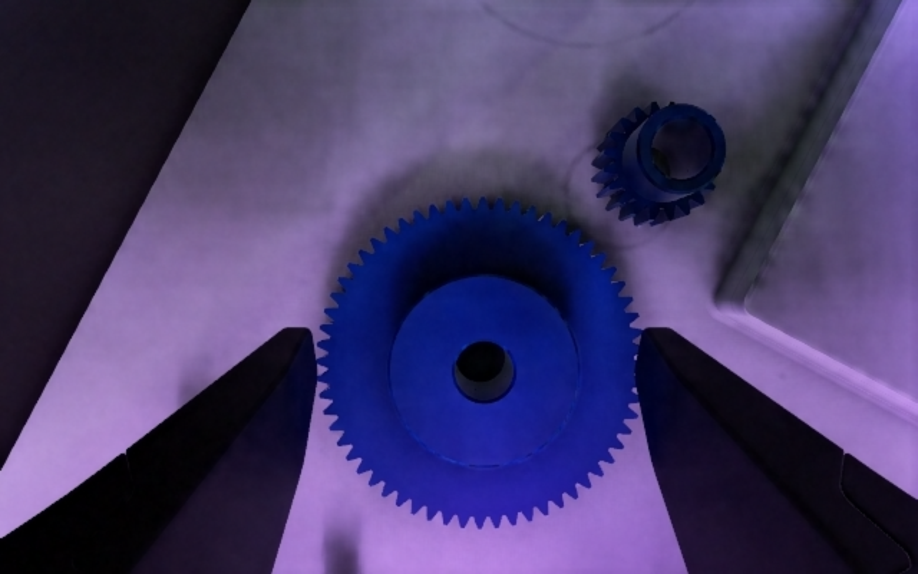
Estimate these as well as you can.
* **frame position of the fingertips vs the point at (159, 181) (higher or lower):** lower
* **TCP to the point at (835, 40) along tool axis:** 0.054 m
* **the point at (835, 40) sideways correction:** 0.074 m right
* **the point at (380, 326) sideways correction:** 0.017 m left
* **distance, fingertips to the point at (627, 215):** 0.043 m
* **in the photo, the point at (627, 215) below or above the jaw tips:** above
